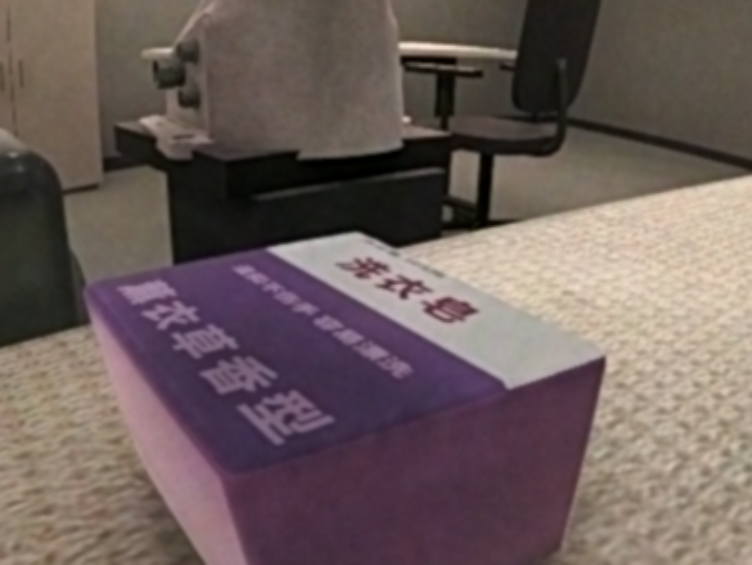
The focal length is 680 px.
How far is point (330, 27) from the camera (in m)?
0.36
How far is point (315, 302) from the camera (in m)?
0.11
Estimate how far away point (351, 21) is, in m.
0.37
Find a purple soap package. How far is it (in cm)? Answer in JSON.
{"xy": [353, 385], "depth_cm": 9.0}
